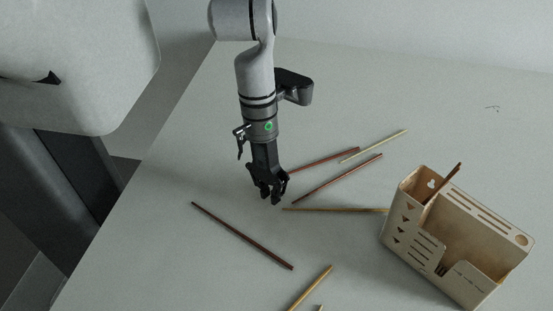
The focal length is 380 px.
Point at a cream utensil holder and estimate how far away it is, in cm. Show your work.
Location: (468, 259)
Opposite edges: (396, 191), (505, 278)
Span in pixels = sqrt((505 - 396)**2 + (278 - 191)**2) = 139 px
True span ~ 22.2 cm
Distance = focal length * true span / span in pixels = 380 * 22.2 / 139 = 60.7 cm
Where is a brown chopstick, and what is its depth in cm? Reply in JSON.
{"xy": [312, 165], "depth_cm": 84.3}
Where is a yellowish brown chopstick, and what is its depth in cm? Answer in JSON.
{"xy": [377, 210], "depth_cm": 77.4}
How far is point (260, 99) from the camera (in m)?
0.568
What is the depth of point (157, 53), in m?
0.602
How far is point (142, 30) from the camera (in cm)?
55.0
